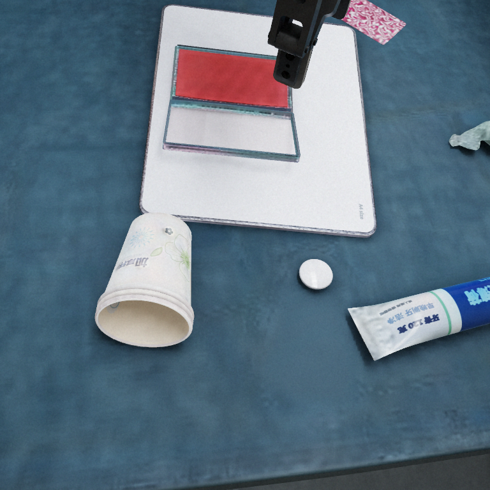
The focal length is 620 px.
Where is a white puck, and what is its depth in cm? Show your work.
Position in the image: (314, 273)
Opposite edges: (303, 262), (327, 286)
Apparent size = sqrt((327 - 303)**2 + (286 - 262)**2) = 34 px
Actual size ~ 3.0 cm
Distance = focal length * actual size / apparent size = 620 * 3.0 / 34 = 54.7 cm
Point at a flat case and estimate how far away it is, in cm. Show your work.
Position in the image: (210, 104)
Opposite edges: (170, 97), (292, 108)
Apparent size = sqrt((292 - 170)**2 + (108 - 97)**2) = 122 px
Actual size ~ 12.4 cm
Distance = focal length * actual size / apparent size = 620 * 12.4 / 122 = 63.0 cm
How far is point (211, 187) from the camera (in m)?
0.57
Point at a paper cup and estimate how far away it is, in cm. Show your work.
Position in the image: (141, 310)
Opposite edges: (95, 320), (191, 320)
Apparent size = 191 - 95 = 96 px
Actual size ~ 7.2 cm
Distance = focal length * actual size / apparent size = 620 * 7.2 / 96 = 46.5 cm
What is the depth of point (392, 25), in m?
0.74
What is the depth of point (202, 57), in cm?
65.2
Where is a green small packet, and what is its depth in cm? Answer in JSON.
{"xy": [465, 139], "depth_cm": 65.0}
